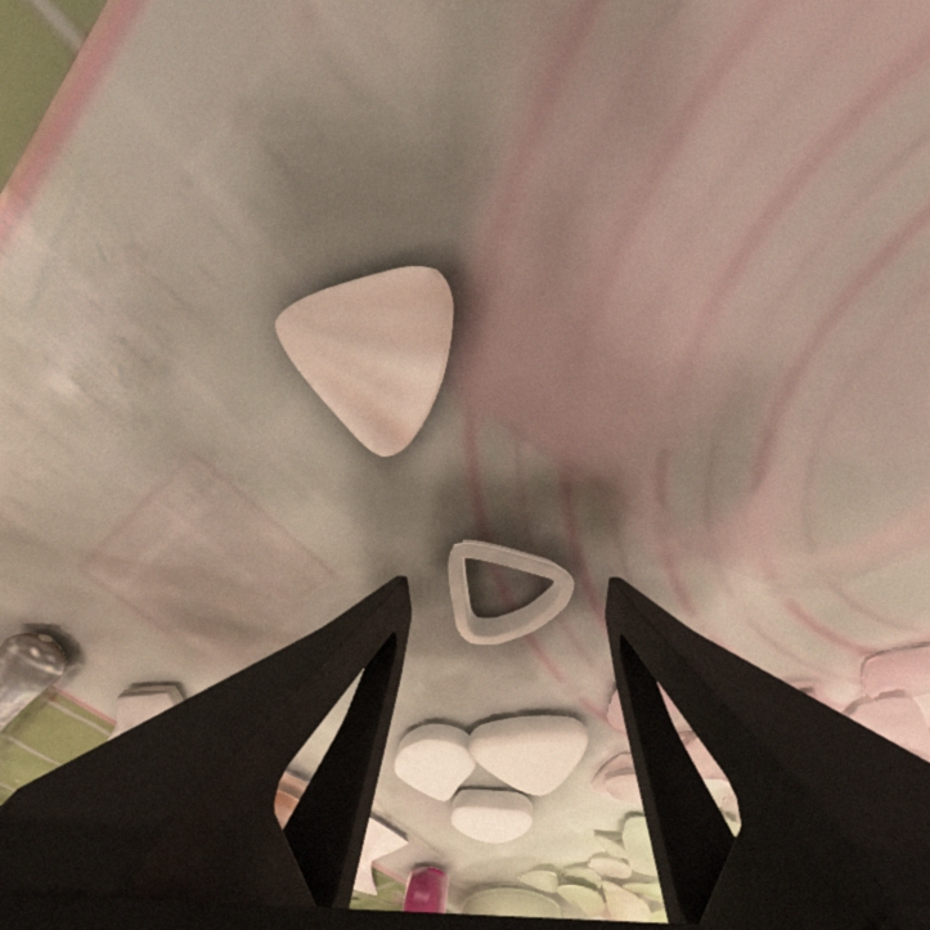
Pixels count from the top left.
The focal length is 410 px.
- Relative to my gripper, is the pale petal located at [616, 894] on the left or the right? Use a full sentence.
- With respect to the fingers, the pale petal located at [616, 894] is located on the right.
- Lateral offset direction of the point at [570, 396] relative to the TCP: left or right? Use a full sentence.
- Compared with the jaws, the point at [570, 396] is off to the right.
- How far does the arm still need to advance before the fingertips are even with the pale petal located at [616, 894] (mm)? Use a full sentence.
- The gripper's remaining advance to be level with the pale petal located at [616, 894] is 6 mm.
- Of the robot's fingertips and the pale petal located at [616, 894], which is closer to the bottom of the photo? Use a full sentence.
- The pale petal located at [616, 894] is closer to the bottom edge than the robot's fingertips.
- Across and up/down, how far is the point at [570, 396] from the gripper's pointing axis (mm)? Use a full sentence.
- The alignment correction needed for the point at [570, 396] in the gripper frame is 15 mm to the right and 52 mm up.
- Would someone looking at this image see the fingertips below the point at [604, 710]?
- No.
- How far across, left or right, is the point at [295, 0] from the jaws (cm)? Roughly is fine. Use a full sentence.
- The arm's lateral step to align the jaws with the point at [295, 0] is 4 cm to the left.
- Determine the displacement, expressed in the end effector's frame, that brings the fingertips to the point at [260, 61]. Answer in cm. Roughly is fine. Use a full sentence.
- The fingertips will meet the point at [260, 61] after a gripper-frame move of 5 cm to the left, 12 cm up and 1 cm forward.
